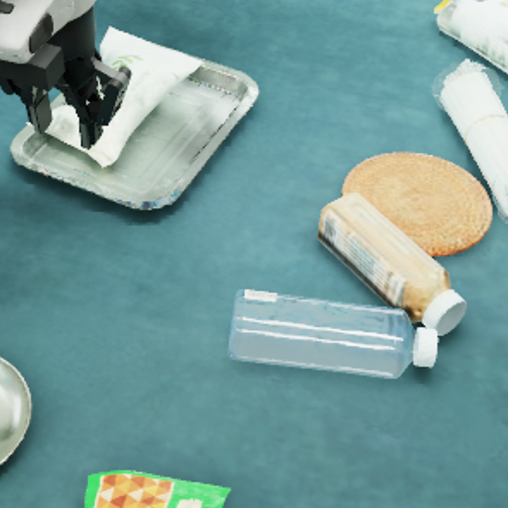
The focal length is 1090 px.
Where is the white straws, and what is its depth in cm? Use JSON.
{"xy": [503, 147], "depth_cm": 113.5}
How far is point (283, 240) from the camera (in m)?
1.053
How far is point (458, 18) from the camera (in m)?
1.337
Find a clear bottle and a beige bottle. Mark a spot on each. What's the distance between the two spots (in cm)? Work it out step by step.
Clear bottle: at (386, 346), depth ≈ 90.5 cm
Beige bottle: at (400, 278), depth ≈ 97.0 cm
Difference in the image plane ≈ 5.1 cm
Depth difference = 97.0 − 90.5 = 6.5 cm
Distance = √(difference in the image plane² + depth difference²) = √(5.1² + 6.5²) = 8.3 cm
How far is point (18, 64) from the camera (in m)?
0.830
